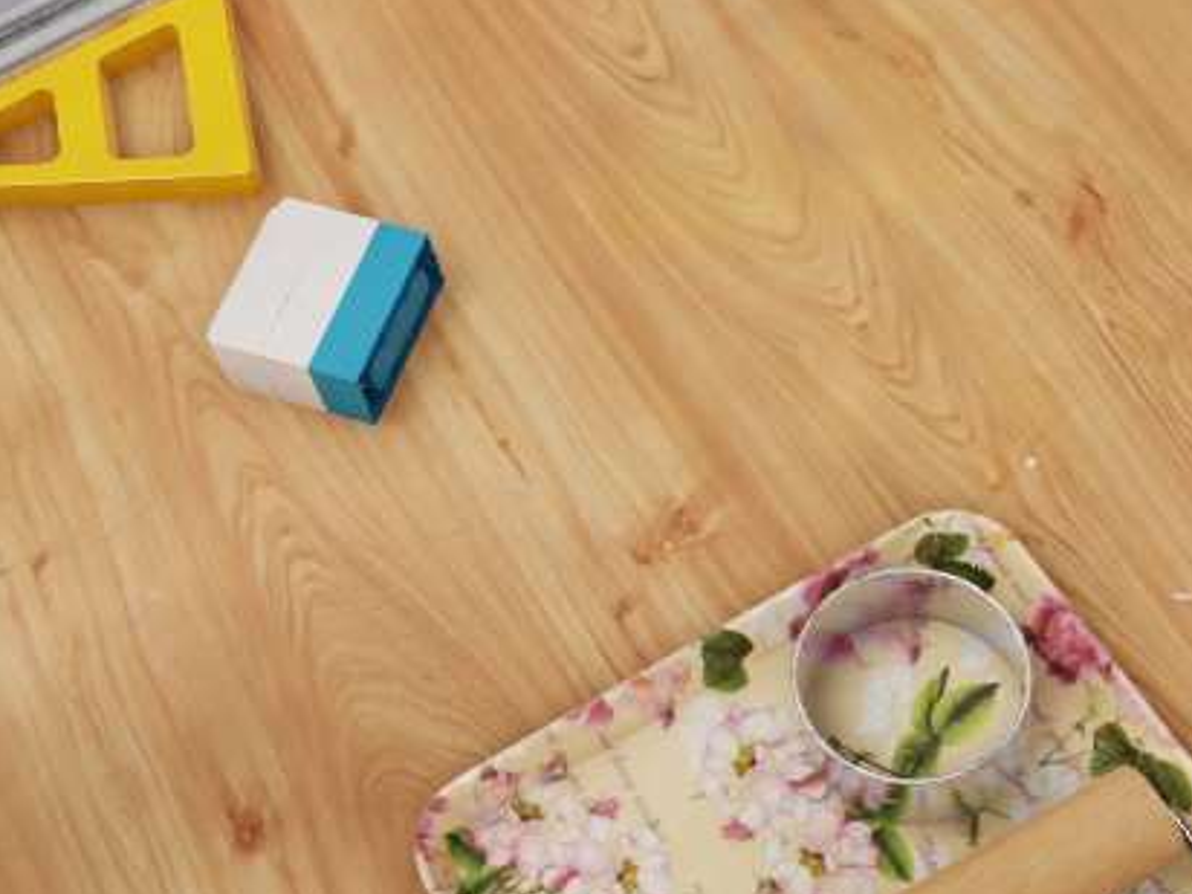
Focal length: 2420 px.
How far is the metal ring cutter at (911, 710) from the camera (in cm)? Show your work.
True size: about 7.7 cm
Endpoints: (911, 567), (911, 823)
Size in the image = 823 - 567 = 256 px
Depth = focal length * true size / size in the image = 2420 * 7.7 / 256 = 72.8 cm
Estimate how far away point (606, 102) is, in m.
0.905
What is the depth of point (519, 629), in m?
0.800
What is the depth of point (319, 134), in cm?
93.0
